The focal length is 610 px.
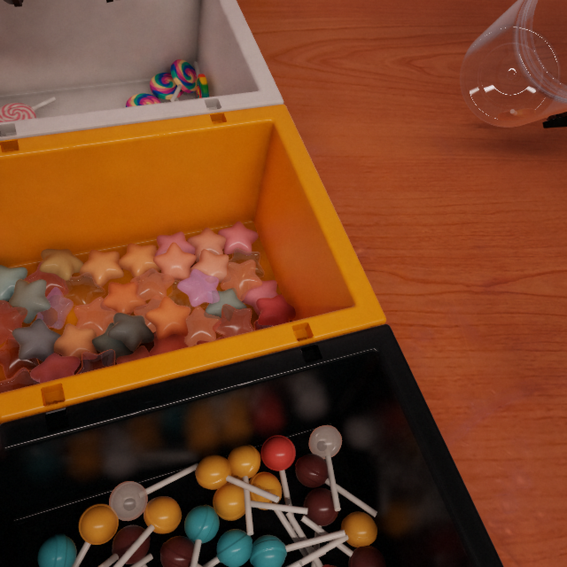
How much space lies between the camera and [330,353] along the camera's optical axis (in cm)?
22.2

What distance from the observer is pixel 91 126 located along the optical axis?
0.262 meters

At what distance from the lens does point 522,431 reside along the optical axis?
30.6cm

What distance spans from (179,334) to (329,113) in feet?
0.642

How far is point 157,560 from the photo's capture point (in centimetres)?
24.5

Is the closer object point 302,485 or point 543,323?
point 302,485

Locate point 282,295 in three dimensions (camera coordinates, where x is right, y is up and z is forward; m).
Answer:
(-0.001, -0.006, 0.309)

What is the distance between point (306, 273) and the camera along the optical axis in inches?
11.02

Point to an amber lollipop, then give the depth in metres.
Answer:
(238, 456), 0.259 metres

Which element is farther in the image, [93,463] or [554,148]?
[554,148]

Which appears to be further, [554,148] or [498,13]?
[498,13]

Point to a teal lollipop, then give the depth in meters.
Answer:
(228,545), 0.240 meters

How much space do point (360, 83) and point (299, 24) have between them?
71 mm

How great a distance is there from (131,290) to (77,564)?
0.124 m

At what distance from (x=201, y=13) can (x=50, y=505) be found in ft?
0.904

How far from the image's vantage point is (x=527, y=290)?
353 millimetres

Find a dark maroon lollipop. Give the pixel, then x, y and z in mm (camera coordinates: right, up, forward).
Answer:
(314, 477), at (13, -83, 259)

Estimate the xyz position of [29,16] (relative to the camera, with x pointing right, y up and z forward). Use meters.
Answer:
(-0.137, 0.144, 0.327)

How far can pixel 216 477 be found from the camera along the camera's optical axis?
253 mm

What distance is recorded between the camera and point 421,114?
1.372ft
